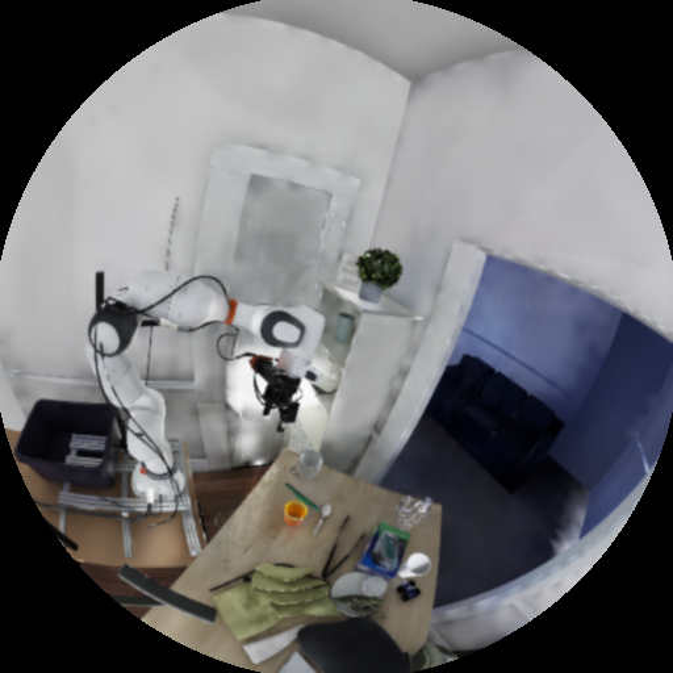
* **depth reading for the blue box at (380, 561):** 499 millimetres.
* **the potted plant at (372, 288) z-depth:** 894 millimetres.
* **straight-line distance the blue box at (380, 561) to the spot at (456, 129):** 1740 millimetres.
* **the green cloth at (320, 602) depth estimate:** 368 millimetres.
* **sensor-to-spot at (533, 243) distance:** 540 millimetres.
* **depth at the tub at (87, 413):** 591 millimetres.
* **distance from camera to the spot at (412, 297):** 1042 millimetres.
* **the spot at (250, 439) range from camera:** 1596 millimetres.
